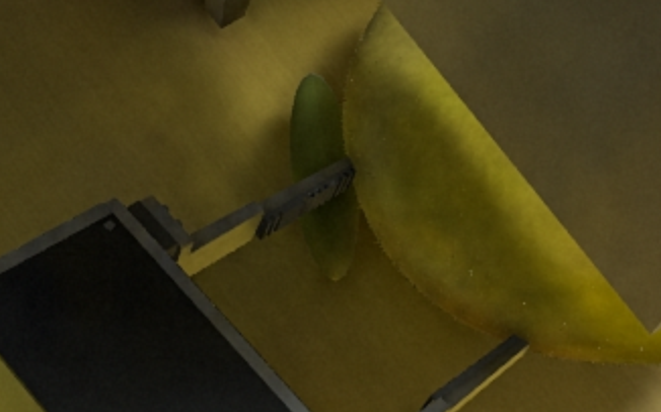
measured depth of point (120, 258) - 0.51 meters.
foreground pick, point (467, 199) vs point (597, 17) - Point (597, 17).
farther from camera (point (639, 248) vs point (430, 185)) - Point (430, 185).
